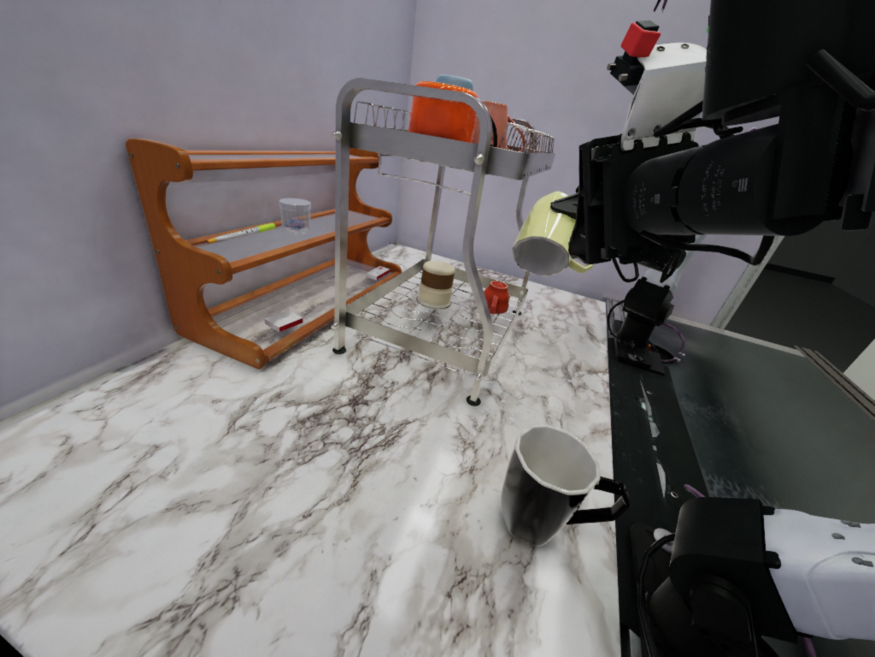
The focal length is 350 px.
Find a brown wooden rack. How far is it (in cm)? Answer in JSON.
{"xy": [240, 321], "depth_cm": 64.2}
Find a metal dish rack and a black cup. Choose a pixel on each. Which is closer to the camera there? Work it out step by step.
Metal dish rack: pixel (378, 139), depth ≈ 45.4 cm
Black cup: pixel (563, 470), depth ≈ 39.6 cm
Comparison: 39.6 < 45.4
Closer to the camera: black cup
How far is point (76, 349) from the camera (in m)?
0.489
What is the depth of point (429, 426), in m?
0.515
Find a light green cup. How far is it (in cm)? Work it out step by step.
Pixel: (548, 251)
Edges: (533, 206), (557, 273)
Size in the image = sqrt((557 - 533)^2 + (273 - 206)^2) = 71 px
Physical size ≈ 11.1 cm
Depth = focal length * physical size / size in the image = 350 * 11.1 / 71 = 54.7 cm
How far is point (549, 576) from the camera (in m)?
0.361
